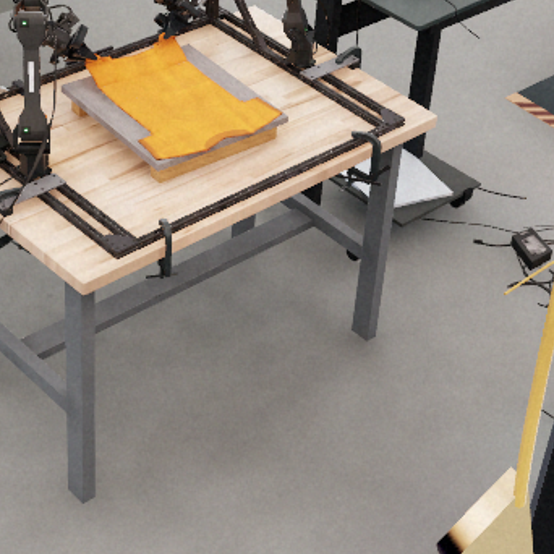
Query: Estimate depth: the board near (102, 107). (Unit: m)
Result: 3.98 m
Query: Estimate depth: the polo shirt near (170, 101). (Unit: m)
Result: 4.02 m
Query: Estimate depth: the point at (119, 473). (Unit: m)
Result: 4.20 m
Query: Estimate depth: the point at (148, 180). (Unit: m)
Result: 3.87 m
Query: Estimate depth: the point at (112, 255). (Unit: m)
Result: 3.61 m
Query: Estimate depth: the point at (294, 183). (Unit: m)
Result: 3.90 m
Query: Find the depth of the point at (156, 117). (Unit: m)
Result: 3.95 m
